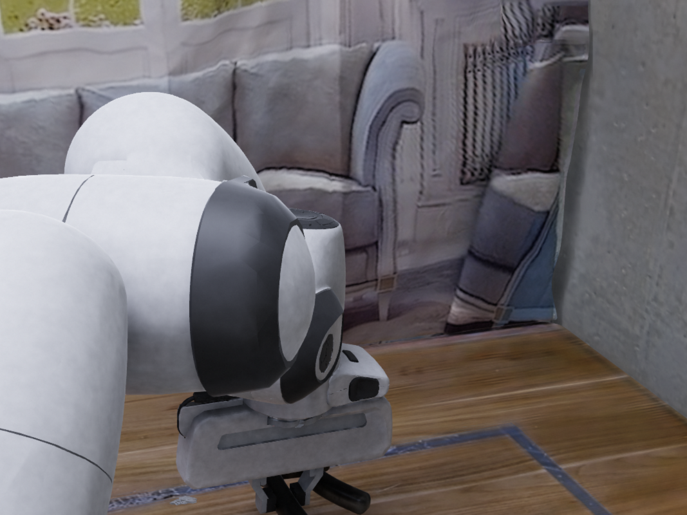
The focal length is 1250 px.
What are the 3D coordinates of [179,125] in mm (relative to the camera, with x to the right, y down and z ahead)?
(-89, -72, 677)

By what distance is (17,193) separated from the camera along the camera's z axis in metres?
0.60

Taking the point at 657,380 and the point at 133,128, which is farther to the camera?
the point at 657,380

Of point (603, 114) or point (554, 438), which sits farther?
point (603, 114)

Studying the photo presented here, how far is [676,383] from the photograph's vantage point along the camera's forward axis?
158.7cm

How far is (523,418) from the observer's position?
5.039 ft

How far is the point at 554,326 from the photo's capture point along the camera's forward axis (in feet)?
5.88

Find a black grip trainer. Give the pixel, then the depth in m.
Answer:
(353, 500), 1.175 m

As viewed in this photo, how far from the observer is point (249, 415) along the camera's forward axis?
3.617ft

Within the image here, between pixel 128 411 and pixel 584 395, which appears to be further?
pixel 584 395

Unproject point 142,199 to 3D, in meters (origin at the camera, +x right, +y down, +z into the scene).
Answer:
(-0.095, -0.028, 0.591)

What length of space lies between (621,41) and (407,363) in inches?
19.72

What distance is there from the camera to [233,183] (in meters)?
0.61

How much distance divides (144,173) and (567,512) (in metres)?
0.83

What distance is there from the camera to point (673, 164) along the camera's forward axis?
5.090 ft

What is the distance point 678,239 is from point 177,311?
1.10 metres

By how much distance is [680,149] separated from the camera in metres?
1.54

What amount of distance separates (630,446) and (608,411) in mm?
84
